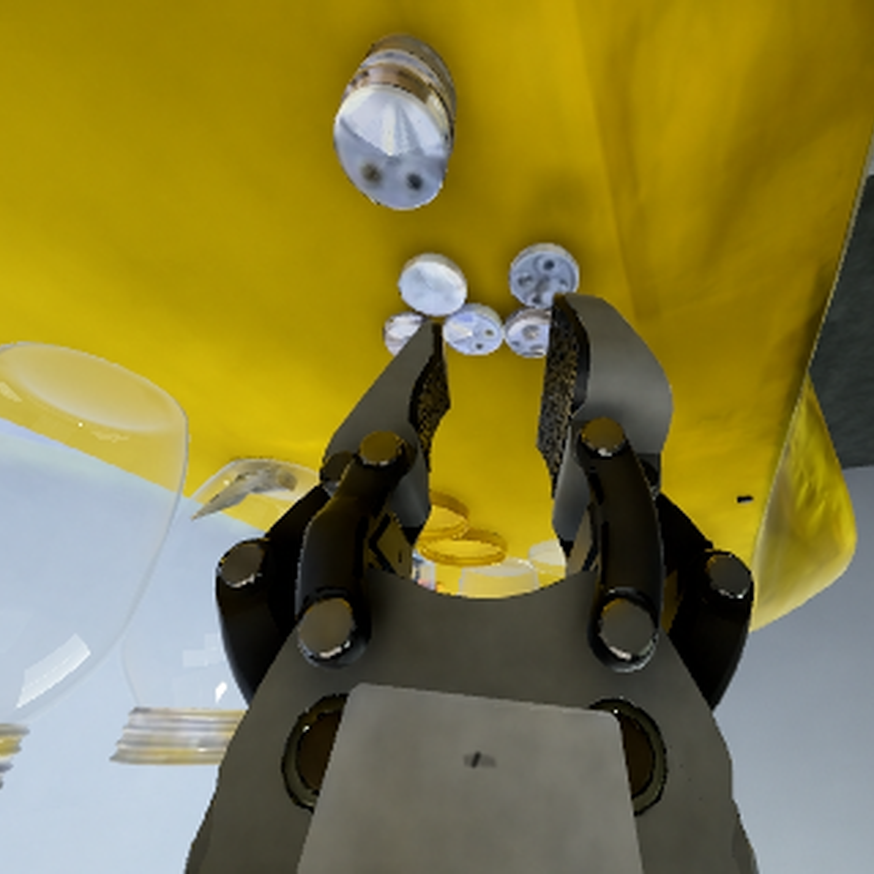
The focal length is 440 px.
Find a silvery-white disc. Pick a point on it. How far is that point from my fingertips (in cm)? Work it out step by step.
Where the fingertips would meet: pixel (496, 328), depth ≈ 12.9 cm
Silvery-white disc: pixel (558, 266), depth ≈ 15.8 cm
Forward = object depth − fingertip depth = 15.8 − 12.9 = 2.9 cm
Right of the fingertips ≈ 2.1 cm
Down from the fingertips ≈ -3.0 cm
Distance = √(forward² + right² + down²) = √(2.9² + 2.1² + (-3.0)²) = 4.7 cm
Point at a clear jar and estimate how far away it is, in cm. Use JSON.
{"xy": [45, 520], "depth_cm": 16.8}
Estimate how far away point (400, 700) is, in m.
0.063
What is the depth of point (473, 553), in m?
0.456
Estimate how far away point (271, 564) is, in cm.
8.1
